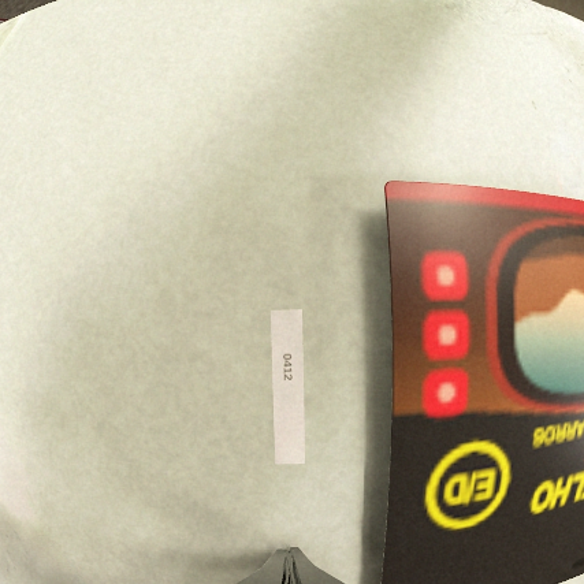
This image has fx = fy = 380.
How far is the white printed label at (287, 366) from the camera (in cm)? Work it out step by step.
Real size ≈ 6.1 cm
Opposite edges: (286, 310), (290, 463)
Size in pixels = sqrt((290 - 286)^2 + (463 - 310)^2) = 153 px
Distance from the camera = focal length * real size / size in pixels = 380 * 6.1 / 153 = 15.2 cm
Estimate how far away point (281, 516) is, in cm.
14.9
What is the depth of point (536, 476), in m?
0.128
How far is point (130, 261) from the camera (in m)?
0.145
